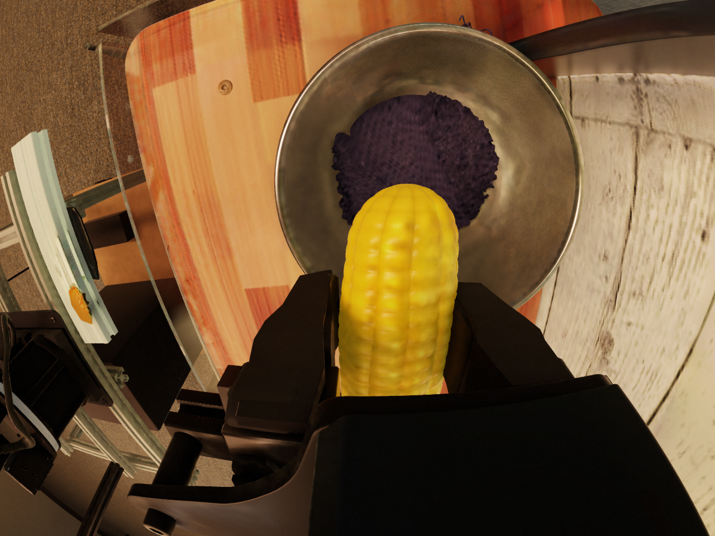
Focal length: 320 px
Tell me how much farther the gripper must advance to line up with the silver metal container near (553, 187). Still 4.2cm.
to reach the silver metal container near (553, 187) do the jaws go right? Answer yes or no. Yes.
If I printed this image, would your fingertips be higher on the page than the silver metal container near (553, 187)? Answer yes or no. No.
